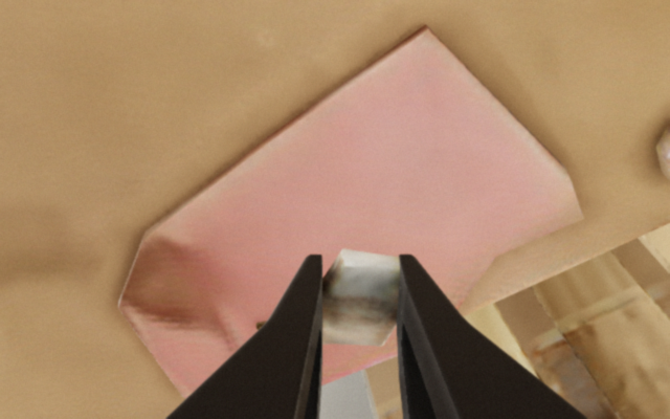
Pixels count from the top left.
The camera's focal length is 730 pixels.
Question: Range to pixel (450, 217) (meters)? Roughly is fine.
Answer: 0.24 m

Question: Could you estimate how far pixel (45, 130) is from the camera (meters)? Roughly is fine.
Answer: 0.20 m

Question: Pixel (138, 28) is how far from the camera (meters)? Roughly is fine.
Answer: 0.19 m

Question: From the camera's point of view, is pixel (659, 7) more than 0.1 m away?
Answer: Yes

Question: Checking: how far is pixel (59, 62) from my camera right now (meters)? Roughly is fine.
Answer: 0.19 m

Question: Depth of pixel (486, 217) from the viewer (meters)? Roughly is fine.
Answer: 0.24 m

Question: Would you say pixel (6, 22) lies more than 0.32 m from where the camera is?
Answer: No

Question: What's the 3D distance pixel (59, 62) to pixel (45, 130) (meters)? Roughly is fine.
Answer: 0.02 m

